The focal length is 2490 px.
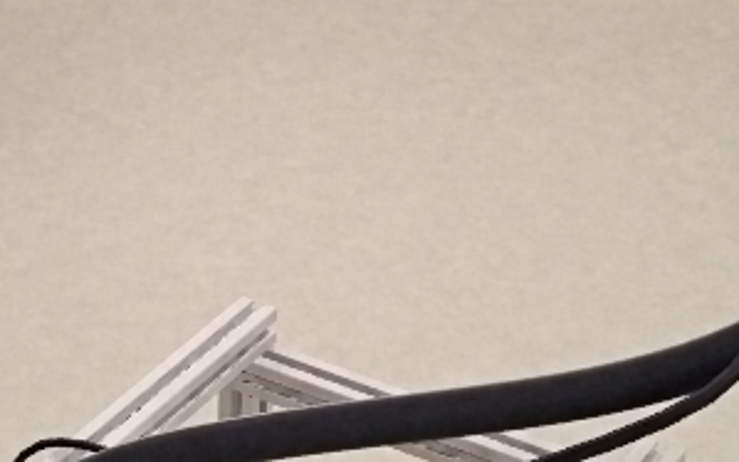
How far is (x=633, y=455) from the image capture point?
1.096 m

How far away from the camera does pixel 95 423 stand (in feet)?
3.597

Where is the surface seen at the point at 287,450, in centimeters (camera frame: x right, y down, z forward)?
(-2.0, 5.3, 60.5)

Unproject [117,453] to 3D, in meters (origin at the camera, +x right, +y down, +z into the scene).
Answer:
(-0.063, 0.056, 0.620)

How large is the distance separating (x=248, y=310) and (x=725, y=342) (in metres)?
0.631

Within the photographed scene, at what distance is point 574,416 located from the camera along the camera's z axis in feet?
1.927

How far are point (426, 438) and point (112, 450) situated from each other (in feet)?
0.269

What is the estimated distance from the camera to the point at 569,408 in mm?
586

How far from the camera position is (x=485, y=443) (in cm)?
113.4

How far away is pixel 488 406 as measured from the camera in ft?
1.936

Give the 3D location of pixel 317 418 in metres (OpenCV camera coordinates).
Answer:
(-0.013, 0.045, 0.602)

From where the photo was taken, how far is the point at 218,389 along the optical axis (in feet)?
3.794

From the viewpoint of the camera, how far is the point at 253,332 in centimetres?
117.1

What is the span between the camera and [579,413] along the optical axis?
58.7cm
